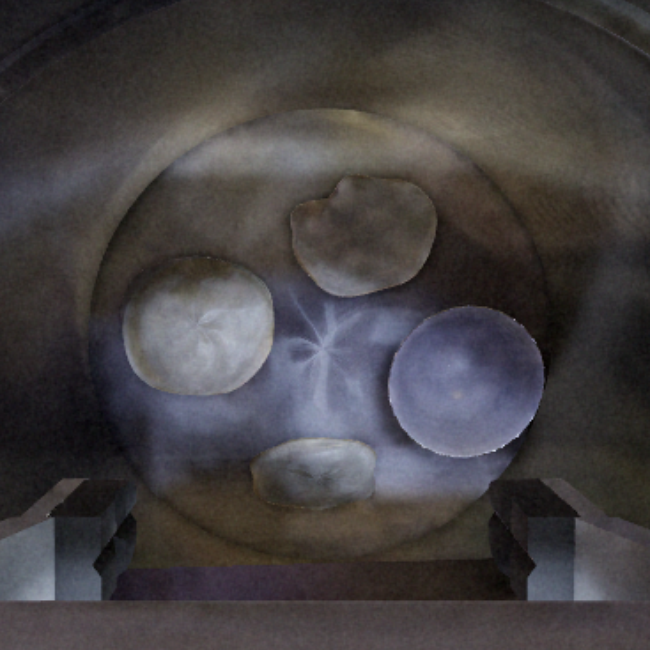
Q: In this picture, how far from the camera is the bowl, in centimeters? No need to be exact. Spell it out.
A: forty-five centimetres
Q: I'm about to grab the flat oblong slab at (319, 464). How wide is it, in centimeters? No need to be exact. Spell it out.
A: eight centimetres
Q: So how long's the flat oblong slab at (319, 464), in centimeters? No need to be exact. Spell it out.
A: twelve centimetres
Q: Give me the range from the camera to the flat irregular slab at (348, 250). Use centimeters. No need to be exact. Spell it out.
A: forty-three centimetres
